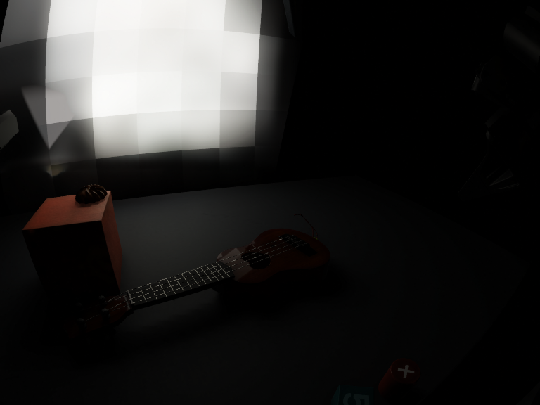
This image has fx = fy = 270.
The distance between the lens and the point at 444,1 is 56.5 centimeters.
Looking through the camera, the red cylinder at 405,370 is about 17.4 centimeters away.
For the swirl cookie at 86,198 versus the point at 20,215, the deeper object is the point at 20,215.
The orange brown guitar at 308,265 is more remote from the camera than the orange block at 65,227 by 9.3 centimeters.
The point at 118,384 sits 17.5 centimeters from the camera.
